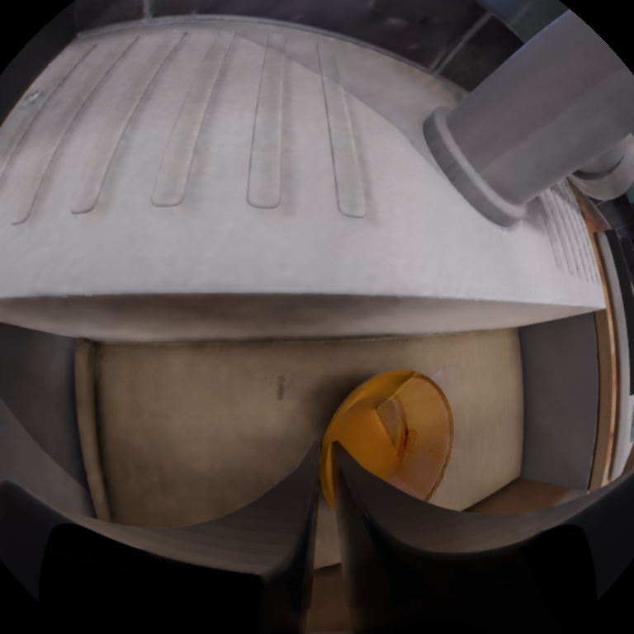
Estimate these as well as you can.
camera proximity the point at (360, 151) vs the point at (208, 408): The point at (360, 151).
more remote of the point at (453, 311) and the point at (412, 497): The point at (453, 311).
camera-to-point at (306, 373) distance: 15 cm.
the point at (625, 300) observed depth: 12 cm.
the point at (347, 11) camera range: 6 cm.
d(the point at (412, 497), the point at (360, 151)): 8 cm.
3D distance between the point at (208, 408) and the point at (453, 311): 12 cm.
